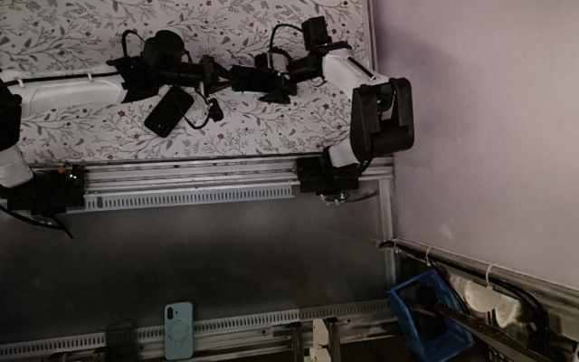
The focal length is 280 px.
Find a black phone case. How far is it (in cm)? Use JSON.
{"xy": [165, 117], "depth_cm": 81.9}
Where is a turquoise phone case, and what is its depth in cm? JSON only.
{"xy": [173, 343], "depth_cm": 78.5}
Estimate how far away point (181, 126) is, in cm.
83.5
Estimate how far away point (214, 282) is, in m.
0.823
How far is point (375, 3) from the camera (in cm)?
97.7
